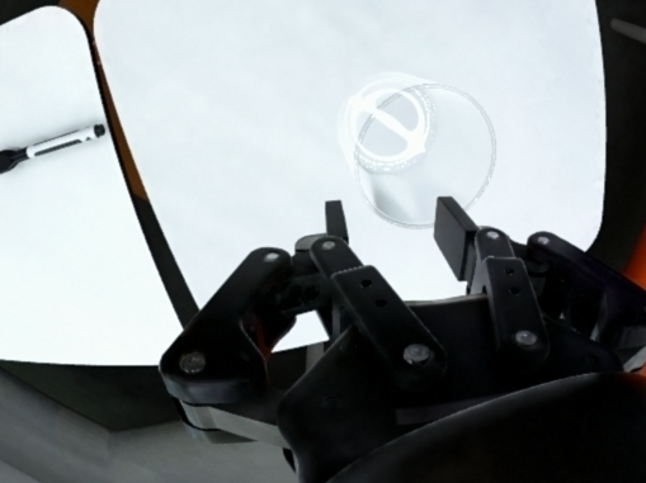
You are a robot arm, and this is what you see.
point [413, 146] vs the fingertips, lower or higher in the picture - Higher.
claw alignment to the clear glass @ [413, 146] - Right by 1.7 inches, up by 0.0 inches.
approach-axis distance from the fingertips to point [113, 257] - 4.3 inches.
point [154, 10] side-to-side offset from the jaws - Left by 5.7 inches.
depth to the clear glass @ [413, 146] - 11.1 inches.
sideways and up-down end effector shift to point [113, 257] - Left by 8.3 inches, down by 3.7 inches.
